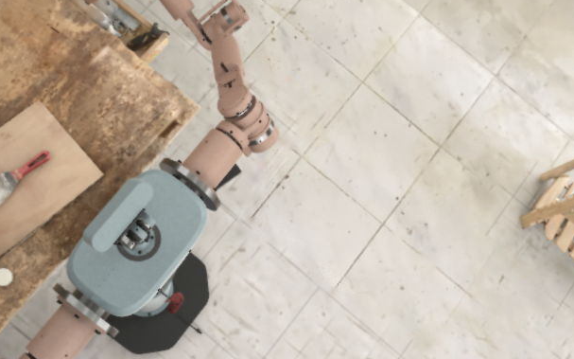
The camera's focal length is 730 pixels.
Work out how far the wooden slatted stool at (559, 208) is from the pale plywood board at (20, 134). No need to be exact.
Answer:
approx 2.1 m
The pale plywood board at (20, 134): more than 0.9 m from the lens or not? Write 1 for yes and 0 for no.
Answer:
1
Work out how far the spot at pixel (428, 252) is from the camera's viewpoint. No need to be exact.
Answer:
Estimated at 3.2 m.
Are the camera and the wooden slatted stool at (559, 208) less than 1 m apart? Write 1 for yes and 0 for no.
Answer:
0
